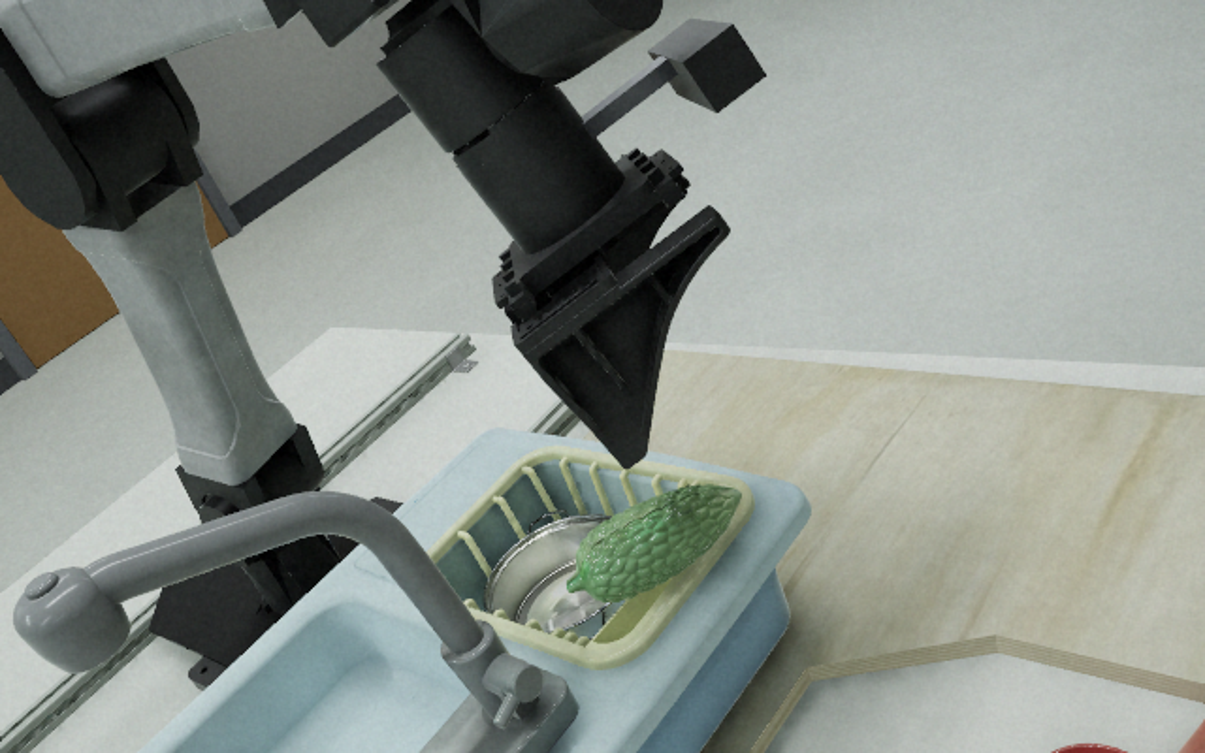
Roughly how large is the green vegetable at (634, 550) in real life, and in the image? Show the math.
True span ≈ 10.3 cm
Edges: (566, 588), (741, 493)
Span in pixels = √((741 - 566)² + (588 - 493)²) = 199 px
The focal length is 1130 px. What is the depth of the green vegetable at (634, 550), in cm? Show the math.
Depth = focal length × true span / span in pixels = 1130 × 10.3 / 199 = 58.5 cm
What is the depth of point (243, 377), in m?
0.721
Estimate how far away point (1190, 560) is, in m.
0.596
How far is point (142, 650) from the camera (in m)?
0.901
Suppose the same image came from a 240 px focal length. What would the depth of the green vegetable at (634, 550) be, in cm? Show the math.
Depth = focal length × true span / span in pixels = 240 × 10.3 / 199 = 12.4 cm
